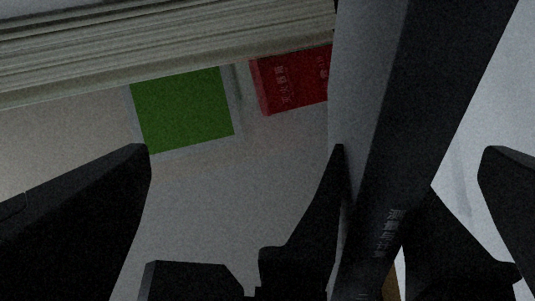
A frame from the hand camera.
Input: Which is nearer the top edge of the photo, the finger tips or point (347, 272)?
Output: The finger tips
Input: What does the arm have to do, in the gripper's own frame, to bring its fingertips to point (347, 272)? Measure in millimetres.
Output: Right by 26 mm, then down by 97 mm, then forward by 60 mm
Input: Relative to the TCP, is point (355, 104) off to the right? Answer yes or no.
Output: Yes
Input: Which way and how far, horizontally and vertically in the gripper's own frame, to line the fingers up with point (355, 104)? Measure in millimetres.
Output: Right by 24 mm, then down by 11 mm
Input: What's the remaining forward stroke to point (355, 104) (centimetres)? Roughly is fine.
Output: 7 cm
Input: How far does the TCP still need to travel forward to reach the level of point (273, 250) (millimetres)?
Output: 25 mm
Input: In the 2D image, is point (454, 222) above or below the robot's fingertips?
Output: Below
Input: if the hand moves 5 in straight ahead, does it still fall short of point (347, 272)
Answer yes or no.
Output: No
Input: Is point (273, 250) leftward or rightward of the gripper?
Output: Left
